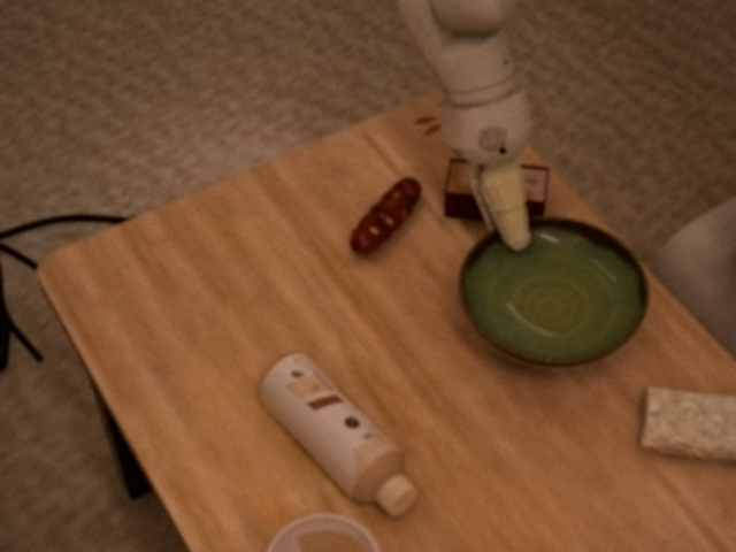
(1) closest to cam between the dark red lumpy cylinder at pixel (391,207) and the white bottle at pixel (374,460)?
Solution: white bottle
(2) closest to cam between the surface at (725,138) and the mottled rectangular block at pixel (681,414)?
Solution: mottled rectangular block at pixel (681,414)
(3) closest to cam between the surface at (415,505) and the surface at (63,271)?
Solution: surface at (415,505)
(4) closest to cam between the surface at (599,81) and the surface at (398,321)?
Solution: surface at (398,321)
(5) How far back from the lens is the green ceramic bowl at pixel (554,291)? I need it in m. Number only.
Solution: 1.48
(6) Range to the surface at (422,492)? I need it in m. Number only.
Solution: 1.38
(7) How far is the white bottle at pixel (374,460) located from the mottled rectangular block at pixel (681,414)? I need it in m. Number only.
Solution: 0.33
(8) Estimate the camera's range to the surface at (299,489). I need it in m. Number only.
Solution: 1.38
